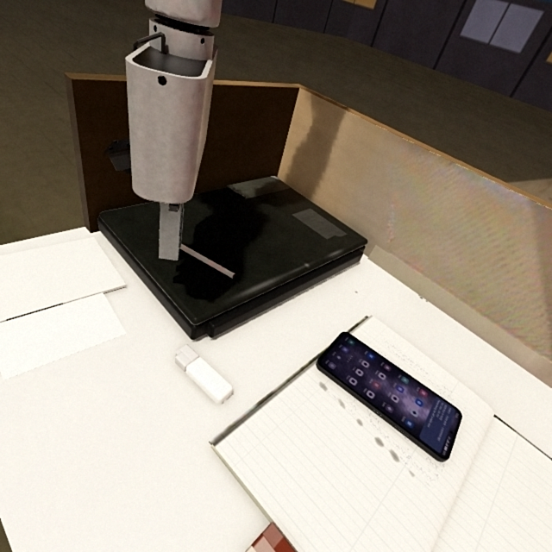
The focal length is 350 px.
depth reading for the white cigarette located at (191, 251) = 46 centimetres
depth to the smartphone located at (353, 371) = 41 centimetres
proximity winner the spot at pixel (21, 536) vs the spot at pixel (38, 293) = the spot at pixel (21, 536)
